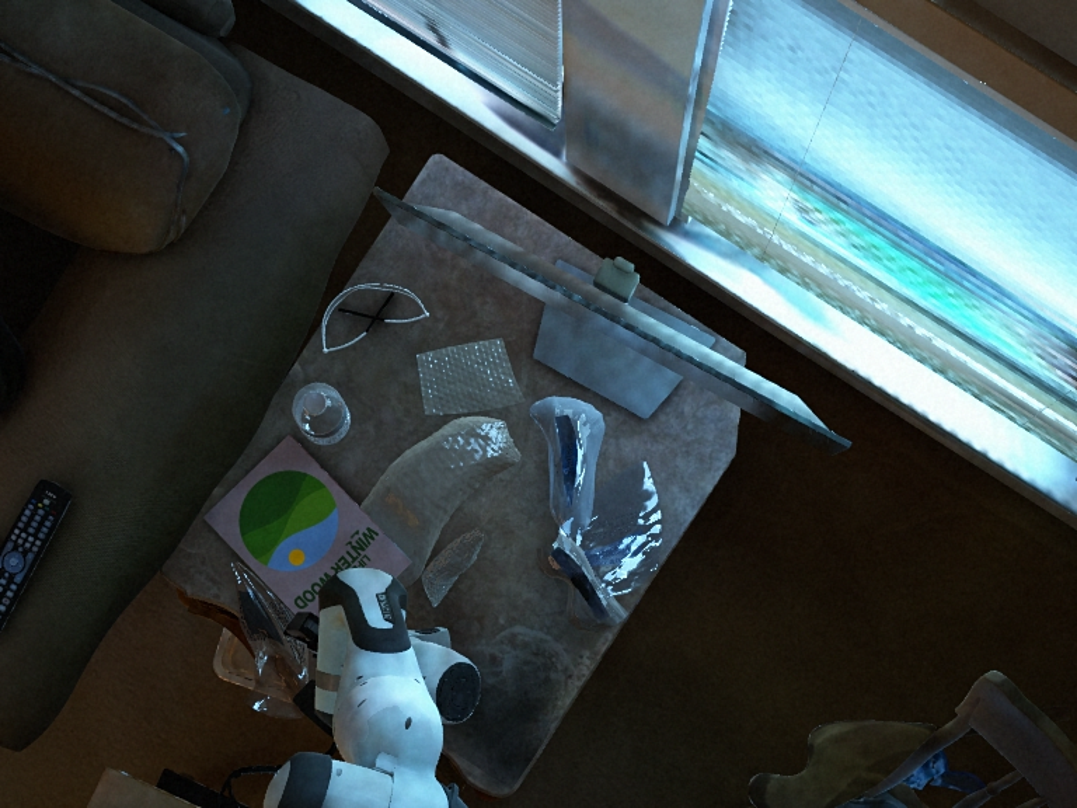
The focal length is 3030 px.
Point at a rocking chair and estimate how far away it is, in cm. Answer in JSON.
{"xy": [870, 755], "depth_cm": 368.1}
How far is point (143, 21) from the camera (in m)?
3.656
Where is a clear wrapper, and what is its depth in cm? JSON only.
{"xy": [627, 525], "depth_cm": 382.9}
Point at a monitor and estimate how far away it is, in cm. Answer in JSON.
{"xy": [637, 372], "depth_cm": 385.5}
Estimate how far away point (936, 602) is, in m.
4.375
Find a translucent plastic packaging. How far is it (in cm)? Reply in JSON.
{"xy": [428, 481], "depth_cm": 379.4}
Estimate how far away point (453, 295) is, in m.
3.873
